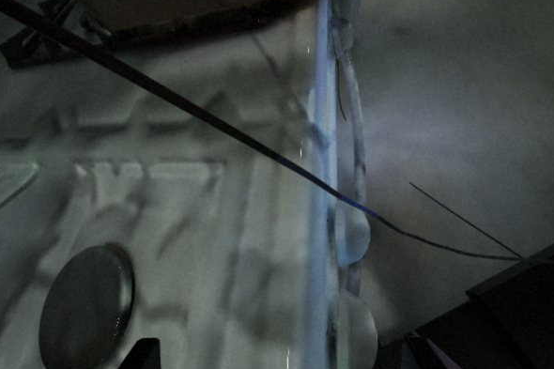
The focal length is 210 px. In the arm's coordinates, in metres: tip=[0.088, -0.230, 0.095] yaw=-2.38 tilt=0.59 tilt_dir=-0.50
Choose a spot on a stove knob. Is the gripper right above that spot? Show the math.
Stove knob: at (355, 345)
Where the gripper would land: (295, 307)
Error right in the picture ≈ 0.034 m
Error up in the picture ≈ -0.032 m
Picture right, in the arm's axes = (cos(yaw), sin(yaw)) = (cos(-2.38), sin(-2.38)) = (-0.724, -0.690)
Picture up, in the arm's axes = (-sin(yaw), cos(yaw)) = (0.690, -0.724)
Move = error right × picture right + error up × picture up = 0.034 × (-0.724, -0.690) + (-0.032) × (0.690, -0.724) = (-0.047, 0.000) m
Goal = tip + move = (0.088, -0.230) + (-0.047, 0.000) = (0.041, -0.230) m
Distance to move = √((-0.047)² + 0.000²) = 0.047 m
Lined up (within 0.02 m)? 0.047 ≥ 0.02, so no
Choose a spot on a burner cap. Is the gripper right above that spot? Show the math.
Burner cap: at (88, 324)
Where the gripper would land: (295, 307)
Error right in the picture ≈ -0.147 m
Error up in the picture ≈ -0.016 m
Picture right, in the arm's axes = (cos(yaw), sin(yaw)) = (cos(-2.38), sin(-2.38)) = (-0.724, -0.690)
Picture up, in the arm's axes = (-sin(yaw), cos(yaw)) = (0.690, -0.724)
Move = error right × picture right + error up × picture up = -0.147 × (-0.724, -0.690) + (-0.016) × (0.690, -0.724) = (0.095, 0.113) m
Goal = tip + move = (0.088, -0.230) + (0.095, 0.113) = (0.183, -0.117) m
Distance to move = √(0.095² + 0.113²) = 0.148 m
Lined up (within 0.02 m)? 0.148 ≥ 0.02, so no
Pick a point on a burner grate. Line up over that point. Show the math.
Burner grate: at (262, 7)
Where the gripper would land: (295, 307)
Error right in the picture ≈ -0.029 m
Error up in the picture ≈ 0.287 m
Picture right, in the arm's axes = (cos(yaw), sin(yaw)) = (cos(-2.38), sin(-2.38)) = (-0.724, -0.690)
Picture up, in the arm's axes = (-sin(yaw), cos(yaw)) = (0.690, -0.724)
Move = error right × picture right + error up × picture up = -0.029 × (-0.724, -0.690) + 0.287 × (0.690, -0.724) = (0.219, -0.188) m
Goal = tip + move = (0.088, -0.230) + (0.219, -0.188) = (0.307, -0.418) m
Distance to move = √(0.219² + (-0.188)²) = 0.289 m
Lined up to begin with (within 0.02 m)? 0.289 ≥ 0.02, so no
